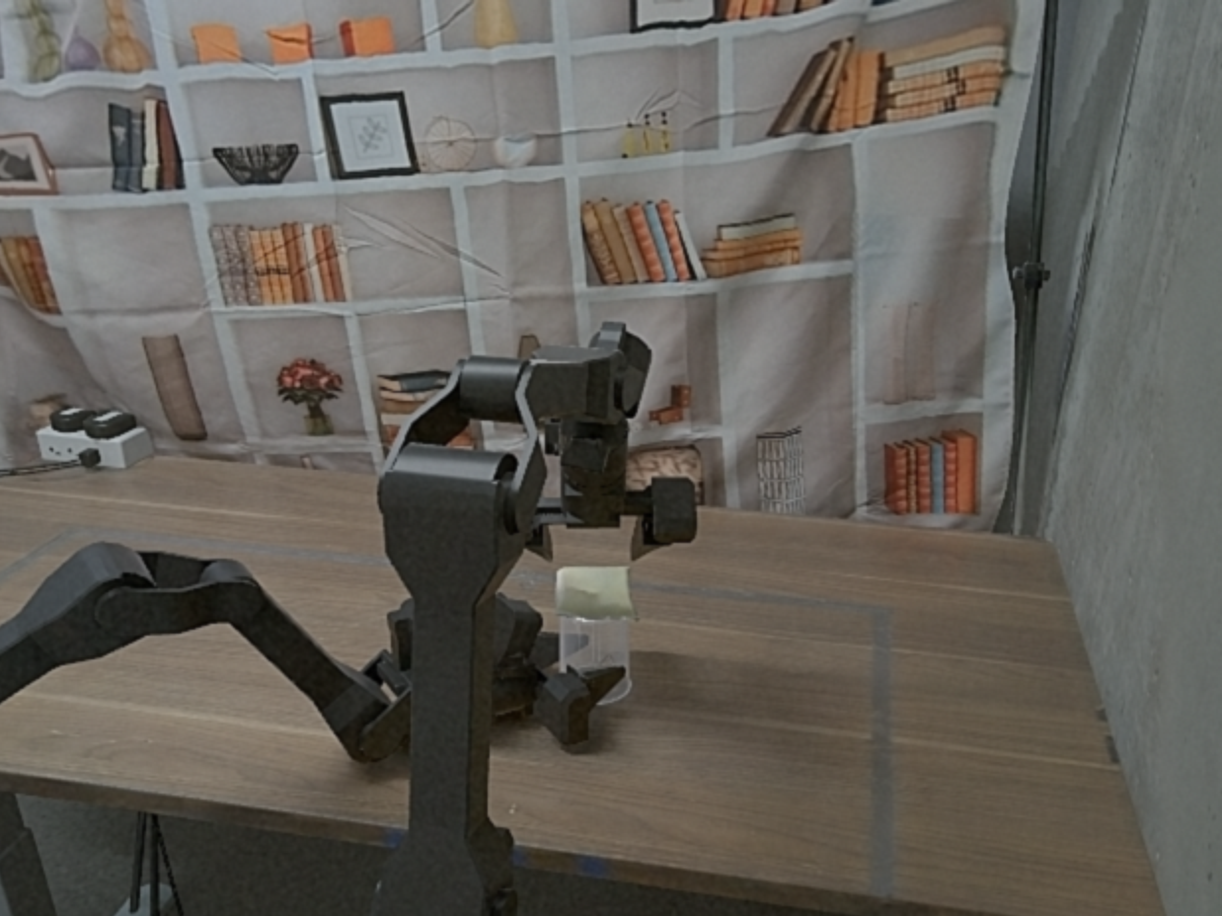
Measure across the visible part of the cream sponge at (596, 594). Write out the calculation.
Physical size ≈ 7.3 cm
Edges: (554, 594), (629, 594)
Apparent size = 629 - 554 = 75 px
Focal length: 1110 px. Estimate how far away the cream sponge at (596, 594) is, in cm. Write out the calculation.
Depth = focal length * physical size / apparent size = 1110 * 7.3 / 75 = 108.0 cm
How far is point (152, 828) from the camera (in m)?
1.972
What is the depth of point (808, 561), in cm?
142.3
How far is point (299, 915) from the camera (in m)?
2.032
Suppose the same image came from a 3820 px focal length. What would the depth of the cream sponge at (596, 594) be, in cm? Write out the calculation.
Depth = focal length * physical size / apparent size = 3820 * 7.3 / 75 = 371.8 cm
